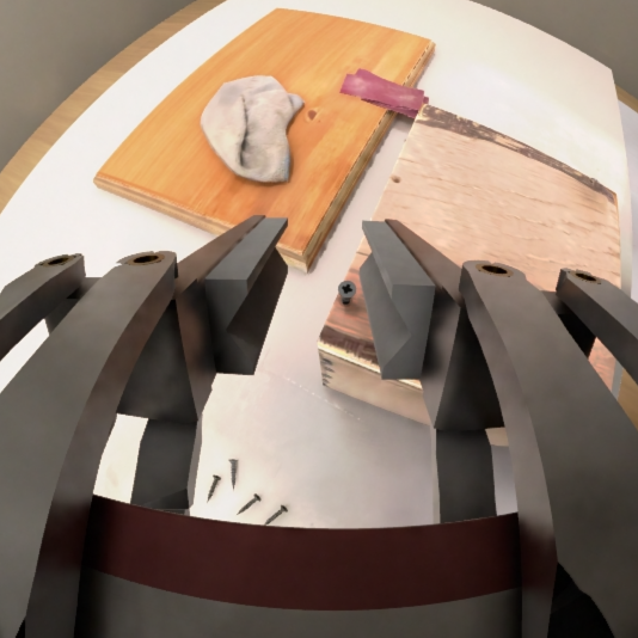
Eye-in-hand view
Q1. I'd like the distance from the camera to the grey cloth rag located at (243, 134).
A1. 32.6 cm, roughly.

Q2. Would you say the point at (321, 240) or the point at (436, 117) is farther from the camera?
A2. It would be the point at (321, 240).

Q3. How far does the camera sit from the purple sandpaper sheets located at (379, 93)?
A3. 35.6 cm from the camera.

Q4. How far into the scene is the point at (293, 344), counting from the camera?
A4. Looks like 29.8 cm.

